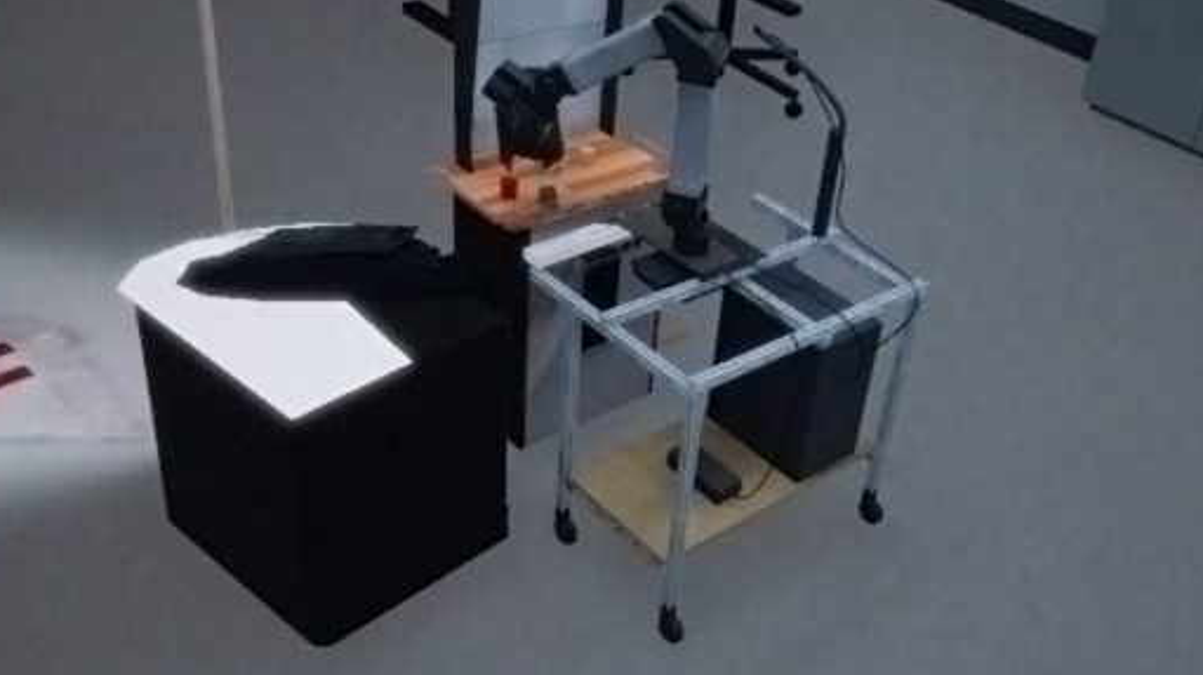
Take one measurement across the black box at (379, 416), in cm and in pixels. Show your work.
Actual span ≈ 61.7 cm
Opposite edges: (160, 464), (508, 389)
Span in pixels = √((508 - 160)² + (464 - 389)²) = 356 px
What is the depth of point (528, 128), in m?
2.080
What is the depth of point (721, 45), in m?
1.955
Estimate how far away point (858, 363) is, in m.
2.209
